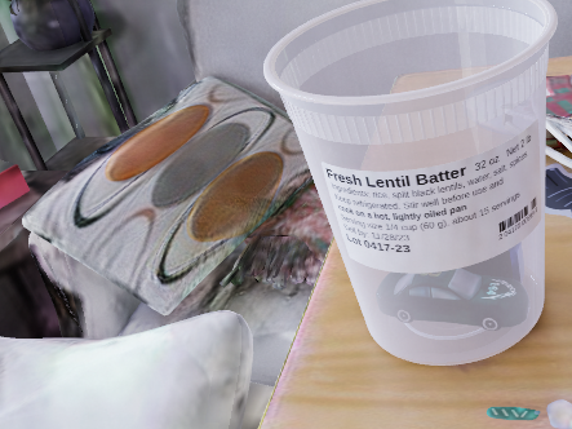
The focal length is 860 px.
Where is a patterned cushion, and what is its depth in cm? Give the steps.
Position in the image: (208, 172)
Edge pixels: (121, 134), (233, 250)
Size in pixels = √((233 - 121)² + (250 - 134)²) = 161 px
Physical size ≈ 27.7 cm
Distance from the camera = focal length · physical size / size in pixels = 860 · 27.7 / 161 = 148.0 cm
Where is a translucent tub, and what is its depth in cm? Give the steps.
Position in the image: (422, 242)
Edge pixels: (308, 167), (544, 178)
Size in pixels = √((544 - 308)² + (178 - 167)²) = 236 px
Physical size ≈ 9.6 cm
Distance from the camera = focal length · physical size / size in pixels = 860 · 9.6 / 236 = 35.0 cm
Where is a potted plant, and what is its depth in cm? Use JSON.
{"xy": [47, 9], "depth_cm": 180.8}
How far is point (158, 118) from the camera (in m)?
1.501
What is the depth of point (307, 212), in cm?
150.3
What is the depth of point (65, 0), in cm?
182.3
